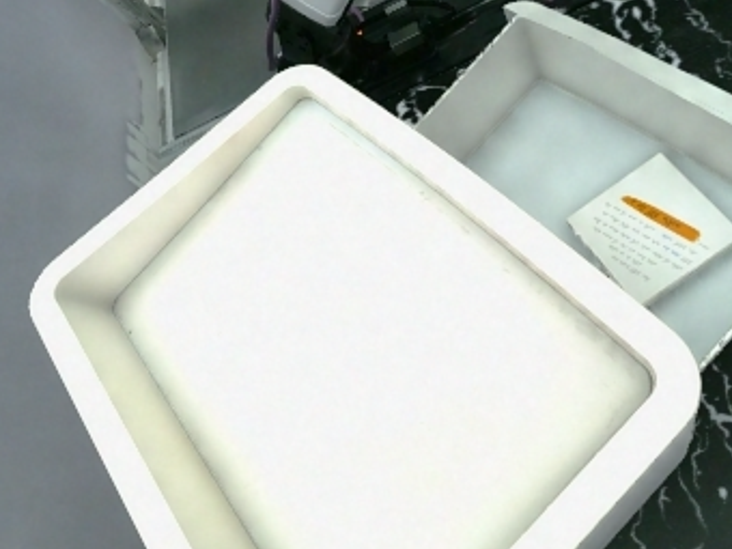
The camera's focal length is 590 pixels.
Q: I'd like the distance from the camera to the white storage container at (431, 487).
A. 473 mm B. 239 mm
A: B.
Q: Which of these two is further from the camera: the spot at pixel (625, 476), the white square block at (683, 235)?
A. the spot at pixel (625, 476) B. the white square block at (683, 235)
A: B.
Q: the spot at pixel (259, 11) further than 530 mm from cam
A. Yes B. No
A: A.
